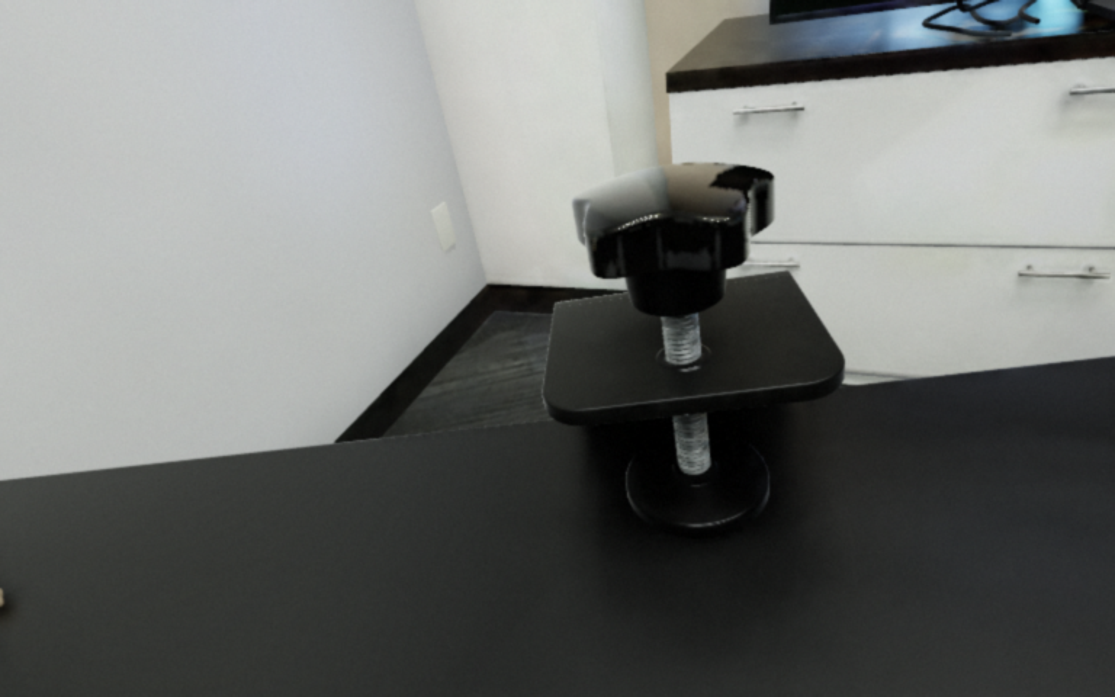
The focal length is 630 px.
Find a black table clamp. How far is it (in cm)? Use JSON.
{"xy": [704, 219], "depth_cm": 12.6}
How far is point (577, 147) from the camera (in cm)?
163.3
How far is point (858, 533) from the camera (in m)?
0.166
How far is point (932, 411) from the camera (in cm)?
19.8
